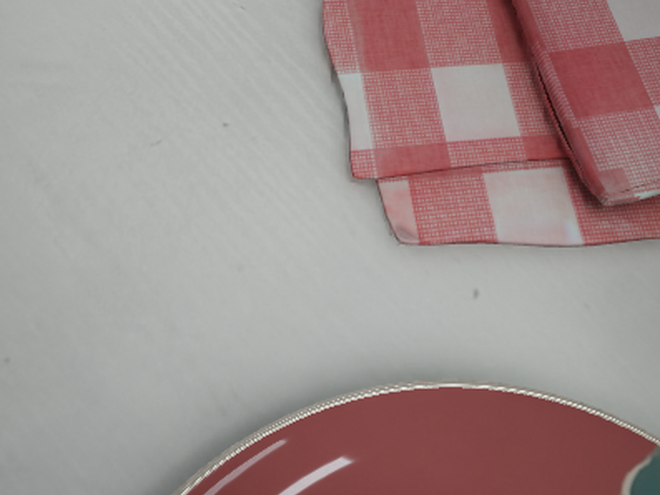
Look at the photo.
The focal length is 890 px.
**In this picture, how far from the camera is the spot at pixel <271, 294>?
1. 29 cm
2. 62 cm
3. 6 cm
4. 13 cm**
1

**Can you tell if the spot at pixel <313, 487> is closer to the camera than the spot at pixel <466, 143>?
1. No
2. Yes**
2

**Work out how far the spot at pixel <100, 67> is from the spot at pixel <35, 459>.
1. 14 cm
2. 9 cm**
1

**What's the camera depth reading for the spot at pixel <398, 220>?
1. 16 cm
2. 54 cm
3. 30 cm
4. 9 cm**
3

**What's the range from the camera to the spot at pixel <35, 459>?
1. 26 cm
2. 55 cm
3. 6 cm
4. 12 cm**
1

**how far apart the spot at pixel <150, 296> and the spot at pixel <398, 220>
1. 5 cm
2. 2 cm
3. 3 cm
4. 8 cm**
4

**I'd like the distance from the camera to the spot at pixel <100, 67>.
1. 22 cm
2. 15 cm
3. 32 cm**
3

**Work out how far the spot at pixel <150, 296> is from the camera's viewpoint.
1. 28 cm
2. 17 cm**
1

